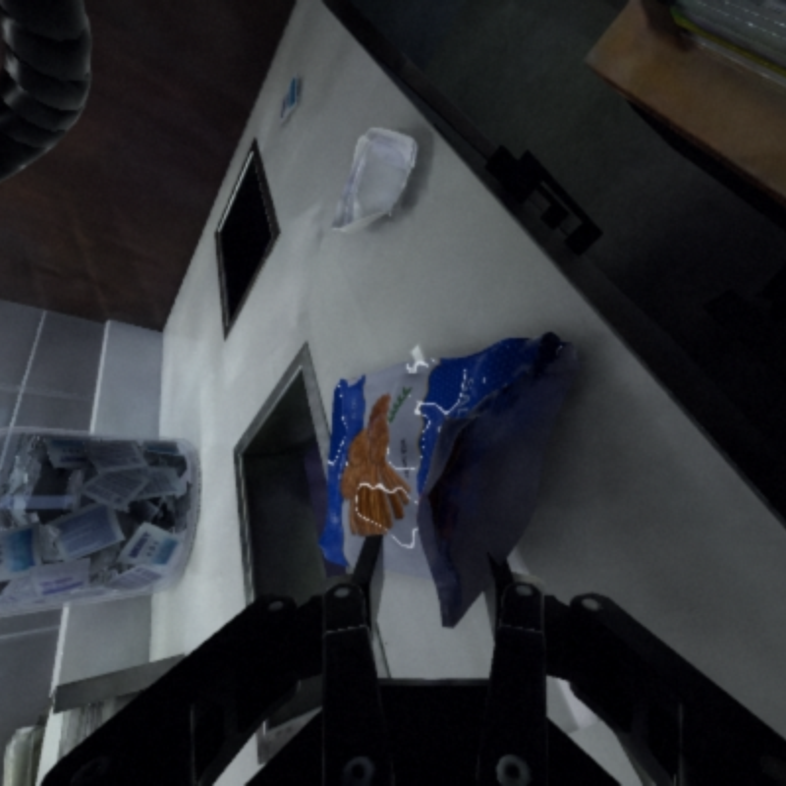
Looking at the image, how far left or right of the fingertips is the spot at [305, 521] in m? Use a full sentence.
The lateral move that lines the hand up with the spot at [305, 521] is 0.141 m left.
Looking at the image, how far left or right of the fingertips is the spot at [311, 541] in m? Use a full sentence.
The lateral move that lines the hand up with the spot at [311, 541] is 0.131 m left.
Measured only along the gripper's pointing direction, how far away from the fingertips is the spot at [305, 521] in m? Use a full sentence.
In the gripper's forward direction, the gap from the tips to the spot at [305, 521] measures 0.263 m.
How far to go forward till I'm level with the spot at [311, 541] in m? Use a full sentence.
For the fingertips to be even with the spot at [311, 541], the arm must advance 0.250 m.
